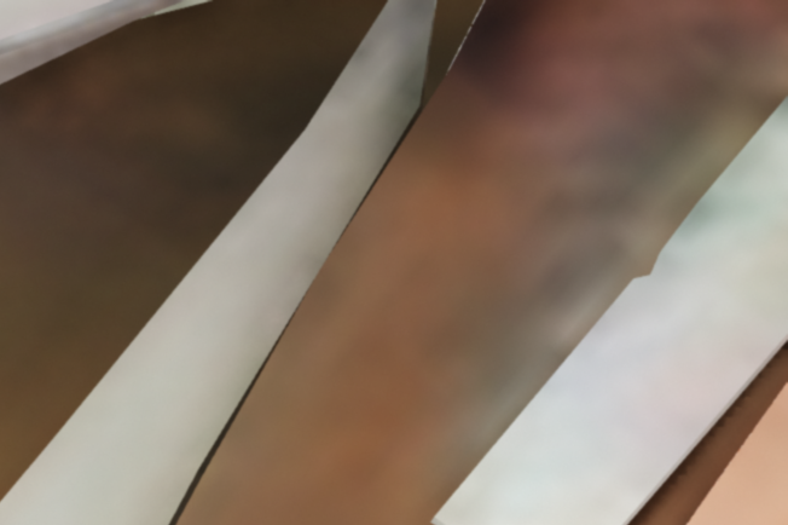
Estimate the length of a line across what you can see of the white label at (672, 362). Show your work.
Real size ~ 2.8 cm
Endpoints: (608, 308), (727, 408)
Size in pixels = sqrt((727 - 608)**2 + (408 - 308)**2) = 155 px
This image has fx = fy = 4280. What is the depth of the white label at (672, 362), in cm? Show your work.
Distance = focal length * real size / size in pixels = 4280 * 2.8 / 155 = 77.3 cm
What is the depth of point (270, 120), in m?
0.86
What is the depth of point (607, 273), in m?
0.76
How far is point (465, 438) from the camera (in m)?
0.75
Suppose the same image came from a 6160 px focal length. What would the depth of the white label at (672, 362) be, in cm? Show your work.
Distance = focal length * real size / size in pixels = 6160 * 2.8 / 155 = 111.3 cm
